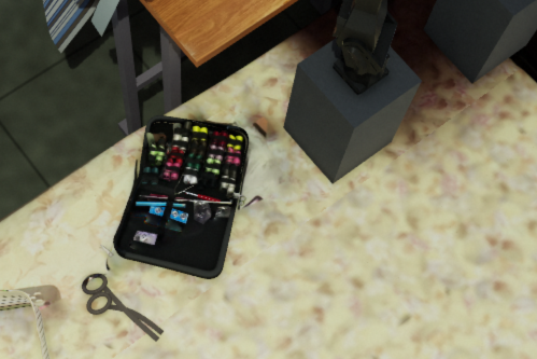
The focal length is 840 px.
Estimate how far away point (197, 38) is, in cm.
132.6
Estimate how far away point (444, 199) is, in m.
1.48
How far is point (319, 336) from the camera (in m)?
1.38
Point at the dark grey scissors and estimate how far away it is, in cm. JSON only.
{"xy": [109, 304], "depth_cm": 137.1}
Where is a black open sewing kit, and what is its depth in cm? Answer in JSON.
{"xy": [179, 246], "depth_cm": 140.9}
